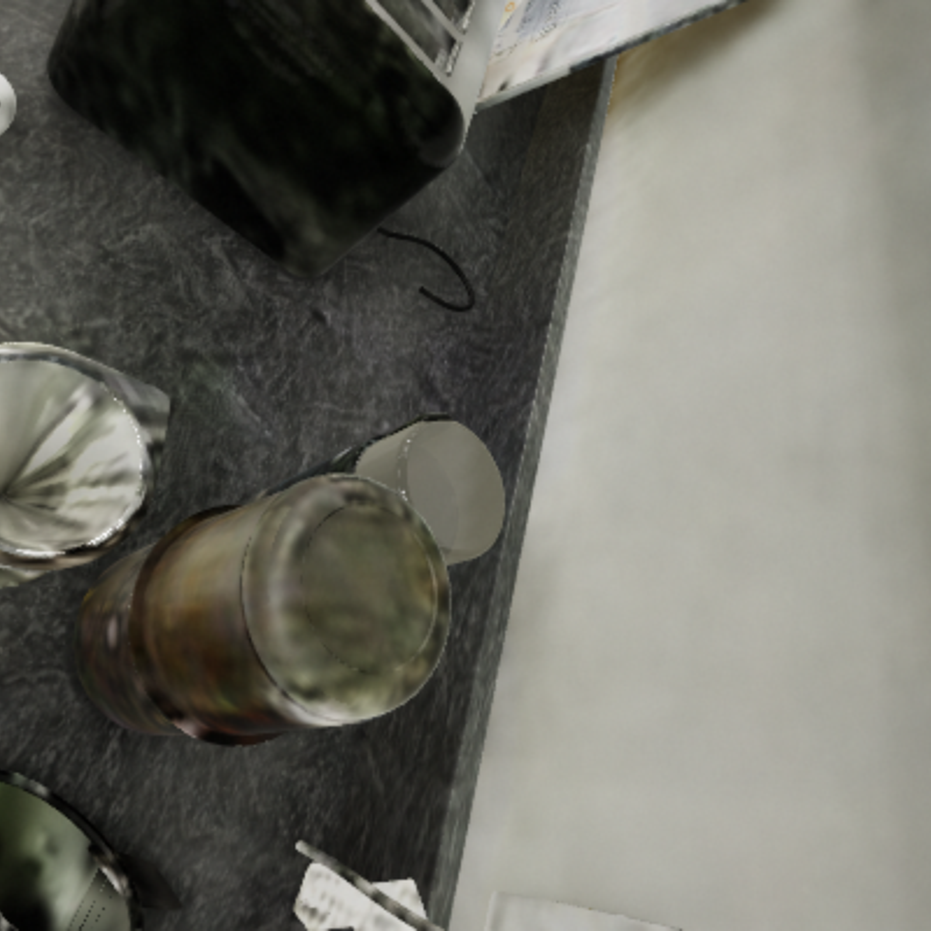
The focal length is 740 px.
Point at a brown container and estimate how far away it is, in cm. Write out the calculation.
Position in the image: (343, 559)
Opposite edges: (233, 505), (289, 730)
Apparent size = sqrt((289 - 233)^2 + (730 - 505)^2) = 232 px
Physical size ≈ 9.8 cm
Distance = focal length * physical size / apparent size = 740 * 9.8 / 232 = 31.3 cm
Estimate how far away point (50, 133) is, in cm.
49.5
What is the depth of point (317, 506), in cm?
28.8
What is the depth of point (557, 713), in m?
0.423
